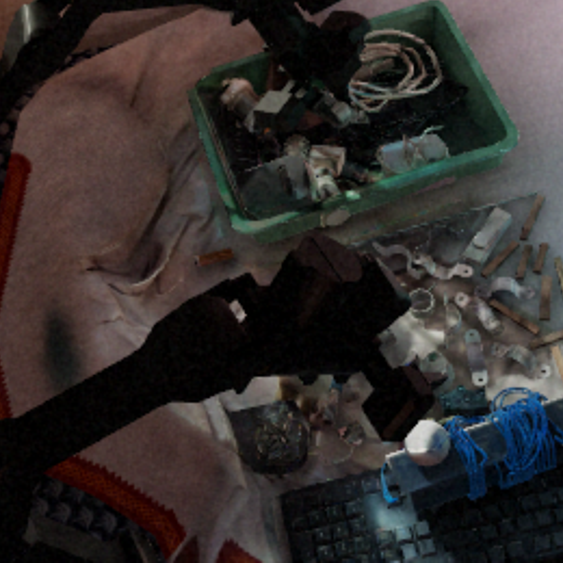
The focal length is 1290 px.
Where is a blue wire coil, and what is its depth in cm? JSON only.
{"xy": [527, 460], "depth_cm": 133.0}
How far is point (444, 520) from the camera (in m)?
1.376
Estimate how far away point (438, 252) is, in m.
1.626
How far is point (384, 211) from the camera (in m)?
1.682
